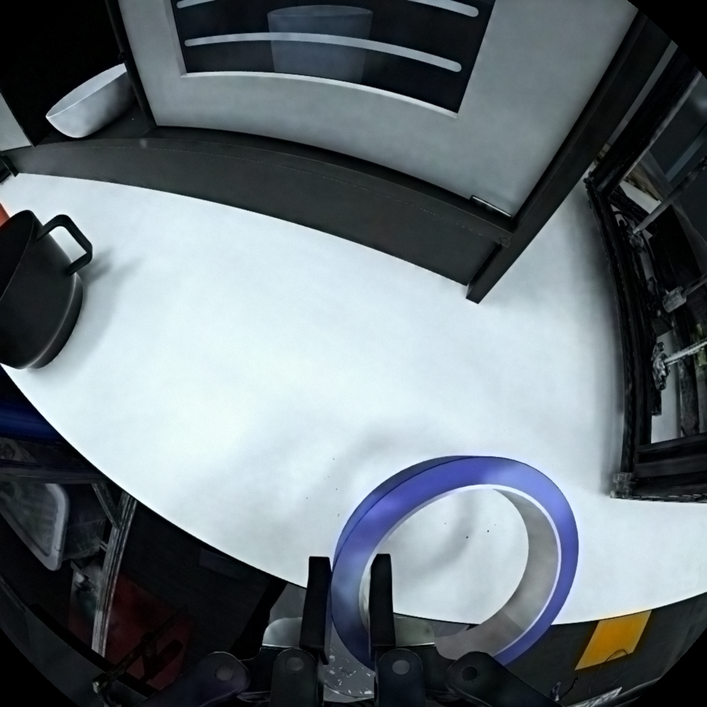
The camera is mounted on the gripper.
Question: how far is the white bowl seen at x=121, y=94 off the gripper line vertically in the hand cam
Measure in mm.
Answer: up by 304 mm

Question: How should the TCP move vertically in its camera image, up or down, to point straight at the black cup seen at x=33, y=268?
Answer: up

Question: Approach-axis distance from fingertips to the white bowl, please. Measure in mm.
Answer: around 170 mm

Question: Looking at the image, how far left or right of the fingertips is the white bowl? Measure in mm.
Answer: left by 231 mm

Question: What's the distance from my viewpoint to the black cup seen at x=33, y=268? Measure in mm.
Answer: around 130 mm

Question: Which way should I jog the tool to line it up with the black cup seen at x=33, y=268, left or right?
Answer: left

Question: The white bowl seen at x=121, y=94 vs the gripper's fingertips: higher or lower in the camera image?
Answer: higher

